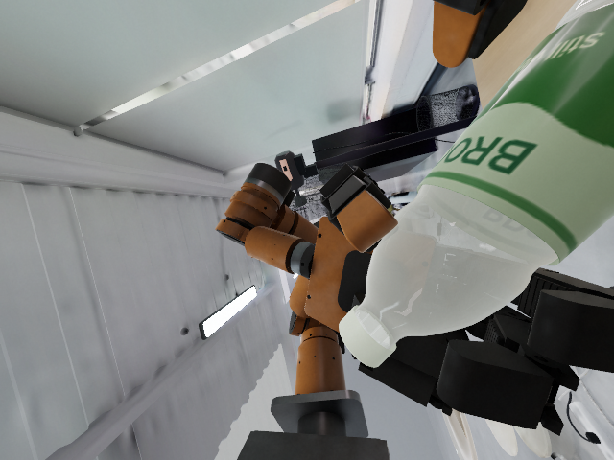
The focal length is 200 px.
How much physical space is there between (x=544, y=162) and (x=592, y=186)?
15 millimetres

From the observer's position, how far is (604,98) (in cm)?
6.3

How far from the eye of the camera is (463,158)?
0.281ft

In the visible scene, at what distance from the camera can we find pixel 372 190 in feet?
0.39

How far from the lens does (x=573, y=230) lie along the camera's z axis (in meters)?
0.07

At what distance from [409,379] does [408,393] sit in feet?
0.04

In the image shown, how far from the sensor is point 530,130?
0.236ft

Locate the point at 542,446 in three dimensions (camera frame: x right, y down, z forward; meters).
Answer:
(1.273, 1.170, 1.090)

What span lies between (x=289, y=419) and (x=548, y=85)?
0.64 meters

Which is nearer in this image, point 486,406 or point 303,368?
point 486,406

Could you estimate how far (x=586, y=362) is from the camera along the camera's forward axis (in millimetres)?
71

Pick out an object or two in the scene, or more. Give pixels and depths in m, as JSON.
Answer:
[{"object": "clear water bottle", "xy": [563, 104], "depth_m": 0.068}]

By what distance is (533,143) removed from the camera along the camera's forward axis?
0.07 m

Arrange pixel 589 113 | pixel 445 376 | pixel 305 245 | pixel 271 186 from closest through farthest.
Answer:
1. pixel 589 113
2. pixel 445 376
3. pixel 305 245
4. pixel 271 186

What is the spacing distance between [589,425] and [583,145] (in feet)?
5.19

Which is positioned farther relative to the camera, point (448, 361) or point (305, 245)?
point (305, 245)

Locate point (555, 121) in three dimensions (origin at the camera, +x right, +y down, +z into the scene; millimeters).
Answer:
(84, -37, 68)

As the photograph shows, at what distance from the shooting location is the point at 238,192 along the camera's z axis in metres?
0.33
